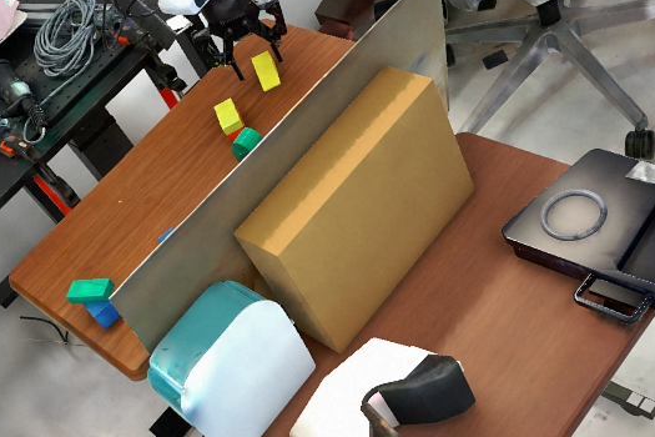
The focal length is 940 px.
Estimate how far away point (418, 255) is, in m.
1.286
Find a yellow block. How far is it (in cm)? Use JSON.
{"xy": [266, 66], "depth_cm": 144.5}
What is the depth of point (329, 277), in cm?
116.9
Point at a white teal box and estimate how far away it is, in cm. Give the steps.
Pixel: (237, 345)
Endpoints: (185, 419), (279, 305)
Span in pixels = √((279 − 185)² + (419 − 305)²) = 148 px
True span ≈ 17.6 cm
Distance from the camera = focal length × true span / span in pixels = 940 × 17.6 / 148 = 111.8 cm
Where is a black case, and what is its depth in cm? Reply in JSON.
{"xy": [608, 216], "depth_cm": 115.6}
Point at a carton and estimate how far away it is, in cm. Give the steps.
Pixel: (372, 181)
Endpoints: (279, 301), (447, 116)
Span in pixels = √((447 − 279)² + (301 − 116)²) = 250 px
True span ≈ 32.7 cm
Distance from the camera = focal length × true span / span in pixels = 940 × 32.7 / 250 = 123.0 cm
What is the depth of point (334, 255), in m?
1.161
